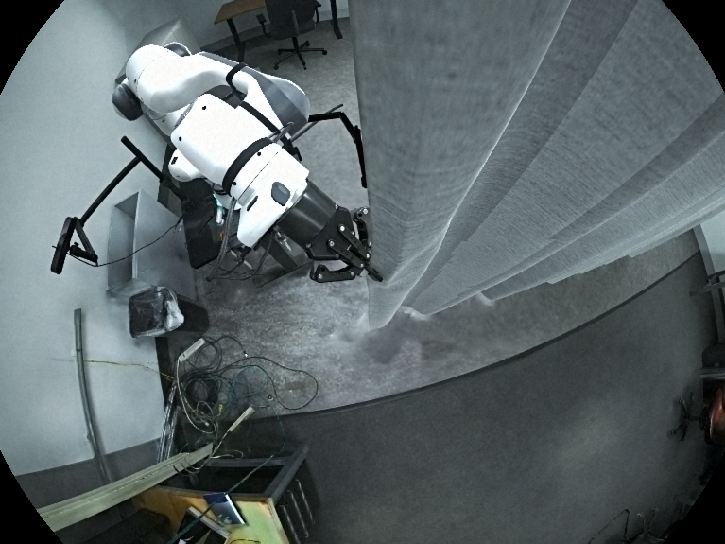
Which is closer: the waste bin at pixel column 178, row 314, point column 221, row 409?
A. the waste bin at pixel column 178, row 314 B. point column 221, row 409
A.
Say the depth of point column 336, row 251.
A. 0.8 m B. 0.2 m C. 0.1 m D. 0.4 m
D.
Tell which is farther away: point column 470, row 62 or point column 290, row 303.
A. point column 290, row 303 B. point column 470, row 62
A.
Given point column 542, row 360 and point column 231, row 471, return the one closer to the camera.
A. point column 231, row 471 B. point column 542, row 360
A.
